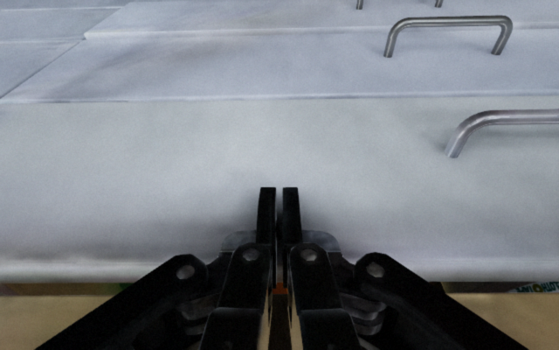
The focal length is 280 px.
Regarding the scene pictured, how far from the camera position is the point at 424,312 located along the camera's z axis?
68 mm

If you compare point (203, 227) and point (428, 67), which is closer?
point (203, 227)

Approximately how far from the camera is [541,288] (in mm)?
260

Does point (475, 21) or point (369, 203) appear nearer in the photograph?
point (369, 203)

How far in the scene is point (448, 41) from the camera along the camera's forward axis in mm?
293

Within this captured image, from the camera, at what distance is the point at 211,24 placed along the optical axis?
1.099 ft

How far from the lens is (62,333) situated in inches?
2.51

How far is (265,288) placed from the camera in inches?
2.93

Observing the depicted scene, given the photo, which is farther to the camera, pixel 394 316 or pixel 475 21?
pixel 475 21

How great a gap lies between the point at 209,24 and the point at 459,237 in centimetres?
33.6

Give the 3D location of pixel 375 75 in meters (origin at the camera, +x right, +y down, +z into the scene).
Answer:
(0.082, -0.085, 0.241)

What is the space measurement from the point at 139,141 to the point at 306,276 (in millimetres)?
154

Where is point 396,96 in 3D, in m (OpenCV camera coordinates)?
(0.092, -0.061, 0.221)

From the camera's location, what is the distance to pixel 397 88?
0.734 ft

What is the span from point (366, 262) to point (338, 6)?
39.2cm

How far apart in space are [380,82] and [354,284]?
194 mm

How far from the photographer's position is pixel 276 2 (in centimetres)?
40.3

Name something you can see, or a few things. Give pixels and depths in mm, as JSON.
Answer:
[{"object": "drawer", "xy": [185, 59], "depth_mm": 277}]
